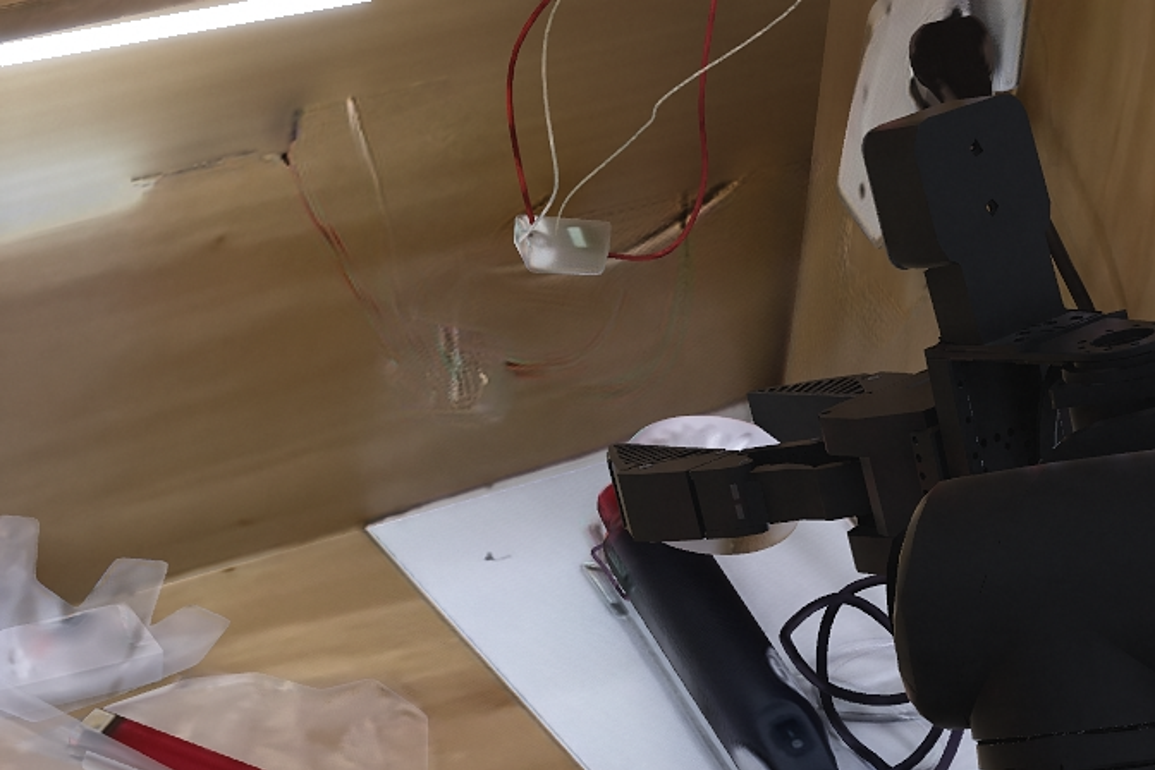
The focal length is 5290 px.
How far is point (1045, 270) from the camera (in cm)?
169.1
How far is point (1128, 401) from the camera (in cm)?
163.2
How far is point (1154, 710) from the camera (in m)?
1.543
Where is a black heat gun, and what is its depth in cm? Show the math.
Pixel: (736, 655)
Edge pixels: (680, 680), (759, 626)
Span in pixels = √((759 − 680)² + (680 − 626)²) = 96 px
True span ≈ 4.0 cm
Distance = focal length × true span / span in pixels = 5290 × 4.0 / 96 = 220.4 cm
